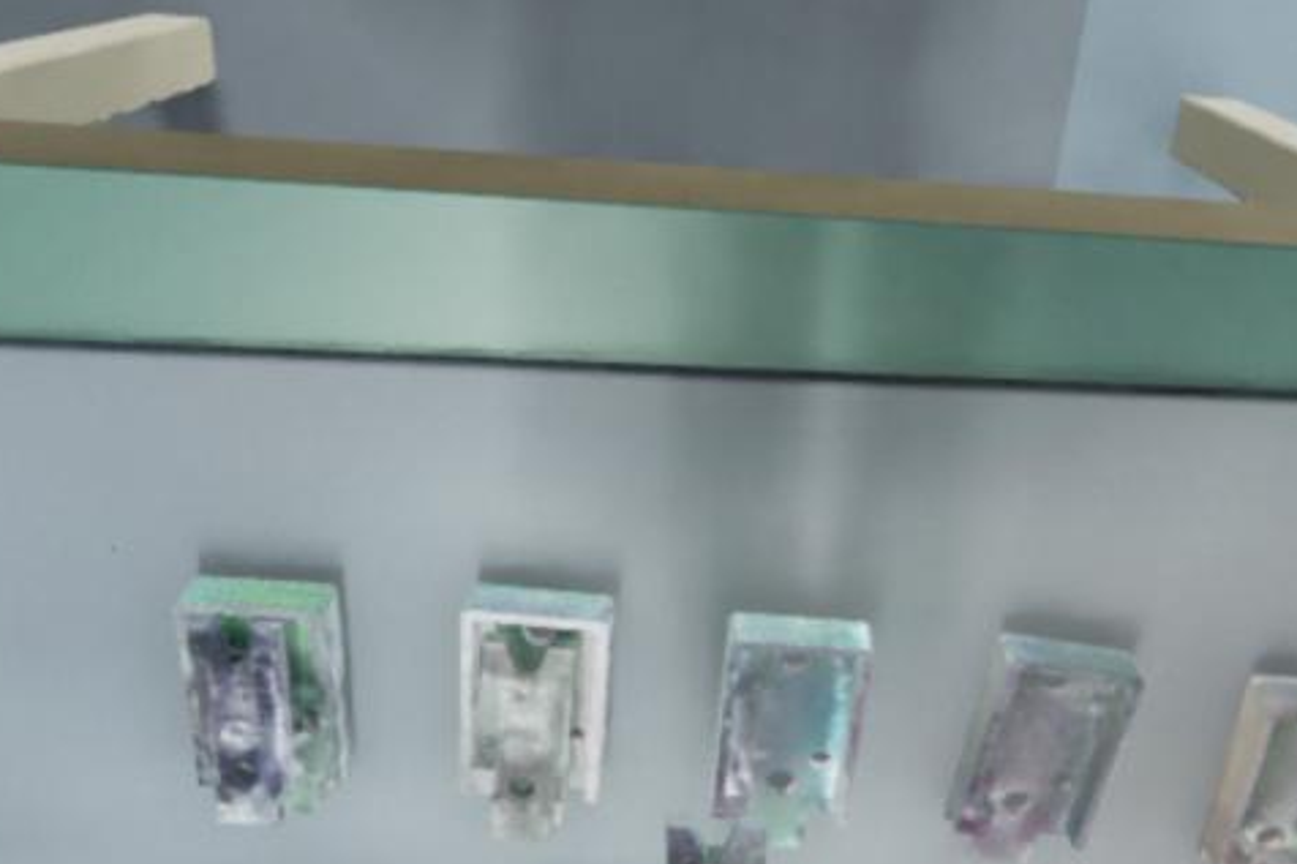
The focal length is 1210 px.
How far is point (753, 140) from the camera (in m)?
0.828
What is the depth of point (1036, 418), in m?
0.150
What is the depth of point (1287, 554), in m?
0.158
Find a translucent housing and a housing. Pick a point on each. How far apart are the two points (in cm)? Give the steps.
Translucent housing: pixel (758, 720), depth ≈ 16.6 cm
Housing: pixel (1039, 729), depth ≈ 16.7 cm
Gap across the image ≈ 3.9 cm
Depth gap = 16.7 - 16.6 = 0.1 cm
Distance = sqrt(gap across the image^2 + depth gap^2) = sqrt(3.9^2 + 0.1^2) = 3.9 cm
